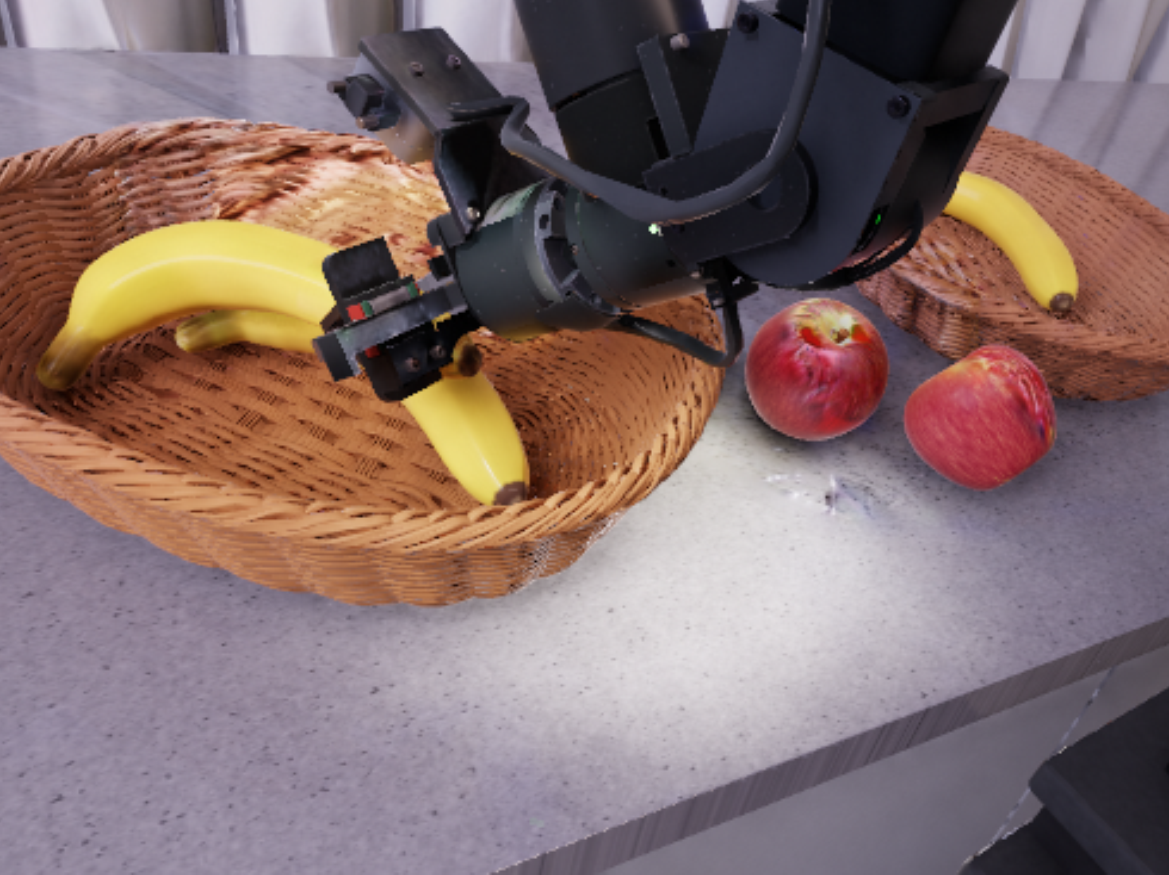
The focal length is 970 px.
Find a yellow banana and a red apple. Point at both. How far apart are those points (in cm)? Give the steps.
Yellow banana: pixel (1055, 275), depth ≈ 69.1 cm
Red apple: pixel (981, 432), depth ≈ 48.7 cm
Difference across the image ≈ 15.7 cm
Depth difference = 69.1 − 48.7 = 20.4 cm
Distance = √(difference across the image² + depth difference²) = √(15.7² + 20.4²) = 25.7 cm
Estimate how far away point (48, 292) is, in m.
0.477
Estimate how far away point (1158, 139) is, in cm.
117.7
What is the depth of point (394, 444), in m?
0.470
